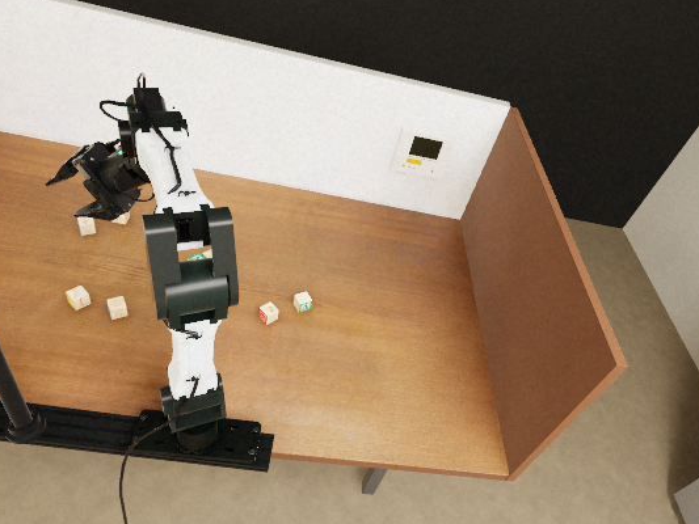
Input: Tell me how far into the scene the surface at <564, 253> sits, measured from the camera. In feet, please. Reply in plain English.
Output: Somewhere near 2.9ft.
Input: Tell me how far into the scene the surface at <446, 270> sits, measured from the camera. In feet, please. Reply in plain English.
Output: Somewhere near 4.4ft.
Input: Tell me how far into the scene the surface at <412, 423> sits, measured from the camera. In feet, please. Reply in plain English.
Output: Somewhere near 3.3ft.
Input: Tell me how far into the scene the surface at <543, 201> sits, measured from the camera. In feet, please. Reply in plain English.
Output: Somewhere near 3.2ft.
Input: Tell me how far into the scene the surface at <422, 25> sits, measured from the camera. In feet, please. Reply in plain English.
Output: Somewhere near 7.4ft.
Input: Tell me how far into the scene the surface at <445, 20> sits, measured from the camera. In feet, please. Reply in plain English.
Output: Somewhere near 7.3ft.
